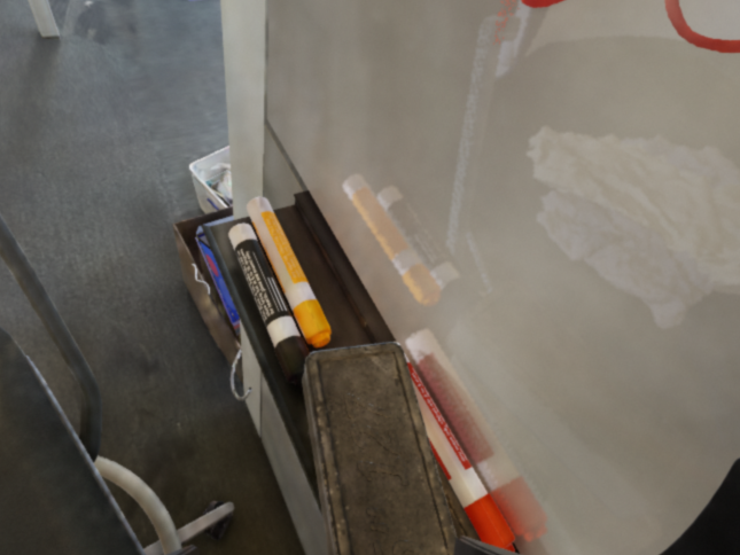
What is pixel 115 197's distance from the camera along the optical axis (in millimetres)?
1443

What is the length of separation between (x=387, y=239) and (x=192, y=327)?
1101 millimetres

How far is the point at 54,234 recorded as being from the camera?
1.333 metres

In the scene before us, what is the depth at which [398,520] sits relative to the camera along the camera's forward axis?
0.206 meters

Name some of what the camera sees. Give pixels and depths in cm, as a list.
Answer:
- orange marker [272, 234]: 32.8 cm
- black-labelled marker [266, 283]: 30.5 cm

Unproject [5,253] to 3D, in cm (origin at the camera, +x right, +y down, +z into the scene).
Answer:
(-25.2, -1.6, 32.9)

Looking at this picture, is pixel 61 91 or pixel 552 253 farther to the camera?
pixel 61 91

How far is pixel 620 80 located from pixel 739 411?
0.295 feet

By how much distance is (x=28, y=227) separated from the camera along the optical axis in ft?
4.363

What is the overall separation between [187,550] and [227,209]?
43.59 inches

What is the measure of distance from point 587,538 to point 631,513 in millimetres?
33

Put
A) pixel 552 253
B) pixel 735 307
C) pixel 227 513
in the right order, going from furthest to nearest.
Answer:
pixel 227 513 > pixel 552 253 > pixel 735 307

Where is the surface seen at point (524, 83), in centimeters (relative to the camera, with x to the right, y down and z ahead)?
(4.9, -6.2, 15.7)

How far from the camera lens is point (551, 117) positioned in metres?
0.152

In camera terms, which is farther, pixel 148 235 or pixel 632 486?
pixel 148 235

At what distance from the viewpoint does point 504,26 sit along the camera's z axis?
0.515 feet

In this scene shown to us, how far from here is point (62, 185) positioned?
1433 millimetres

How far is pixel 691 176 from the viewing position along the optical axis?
4.79 inches
